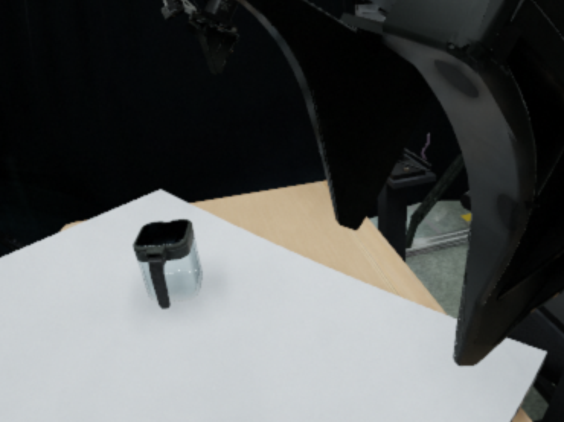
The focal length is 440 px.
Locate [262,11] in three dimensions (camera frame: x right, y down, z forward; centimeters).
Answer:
(-0.7, -7.1, 14.4)

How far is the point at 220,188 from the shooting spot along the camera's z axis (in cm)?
186.9

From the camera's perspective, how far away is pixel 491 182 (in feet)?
0.25

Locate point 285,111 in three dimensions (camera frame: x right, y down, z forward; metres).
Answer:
(0.015, -0.431, 1.859)

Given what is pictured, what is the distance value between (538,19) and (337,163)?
0.14 meters

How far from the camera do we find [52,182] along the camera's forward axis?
1765mm

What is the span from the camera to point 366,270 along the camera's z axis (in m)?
0.63

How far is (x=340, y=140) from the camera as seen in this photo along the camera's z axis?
17.9cm

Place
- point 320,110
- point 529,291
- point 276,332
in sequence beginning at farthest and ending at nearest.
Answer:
point 276,332 > point 320,110 > point 529,291

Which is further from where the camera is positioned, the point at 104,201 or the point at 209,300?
the point at 104,201

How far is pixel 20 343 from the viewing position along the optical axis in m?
0.50

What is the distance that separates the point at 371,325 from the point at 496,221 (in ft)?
1.43

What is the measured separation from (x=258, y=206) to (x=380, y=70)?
69.9 centimetres

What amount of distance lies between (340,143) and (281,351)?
1.140 ft

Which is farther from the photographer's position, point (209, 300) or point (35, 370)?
point (209, 300)

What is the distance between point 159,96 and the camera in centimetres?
170.2

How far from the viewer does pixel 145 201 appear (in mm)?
885
